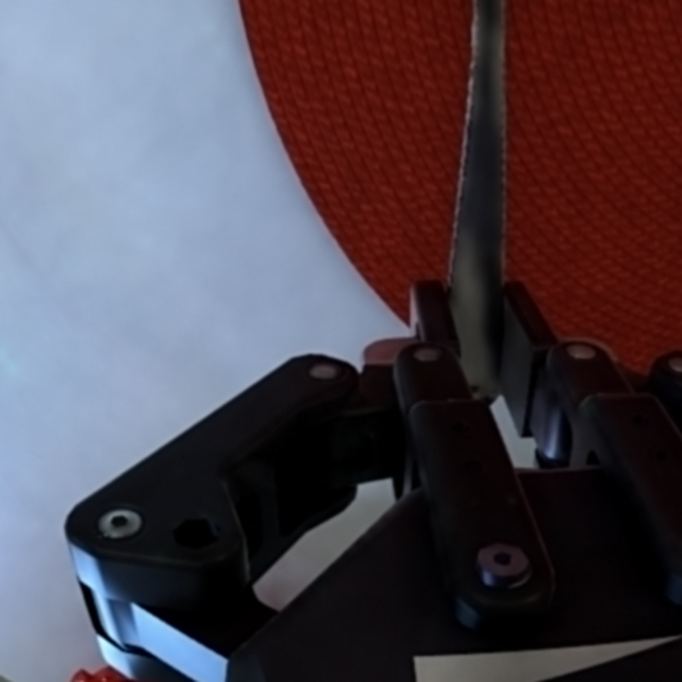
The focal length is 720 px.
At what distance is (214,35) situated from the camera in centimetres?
18.8

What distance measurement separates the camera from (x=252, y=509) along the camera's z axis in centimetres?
10.9

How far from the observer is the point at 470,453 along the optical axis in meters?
0.09

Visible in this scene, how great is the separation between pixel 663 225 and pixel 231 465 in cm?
17.5

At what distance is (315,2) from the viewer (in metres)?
0.18

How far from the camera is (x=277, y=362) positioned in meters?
0.25

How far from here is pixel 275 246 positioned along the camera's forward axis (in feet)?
0.74

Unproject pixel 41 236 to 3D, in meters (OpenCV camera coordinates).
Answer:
(-0.100, -0.034, 0.226)

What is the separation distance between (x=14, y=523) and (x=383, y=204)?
23.3 cm

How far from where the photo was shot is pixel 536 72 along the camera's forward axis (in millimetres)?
190

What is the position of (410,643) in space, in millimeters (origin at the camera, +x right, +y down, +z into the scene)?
(7, 31, 71)

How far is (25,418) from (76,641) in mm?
175

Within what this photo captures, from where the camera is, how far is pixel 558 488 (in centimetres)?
9.6

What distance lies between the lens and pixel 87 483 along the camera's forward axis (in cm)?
29.3

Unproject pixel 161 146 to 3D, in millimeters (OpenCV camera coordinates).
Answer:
(-54, -58, 208)

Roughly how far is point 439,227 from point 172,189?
8.3 cm
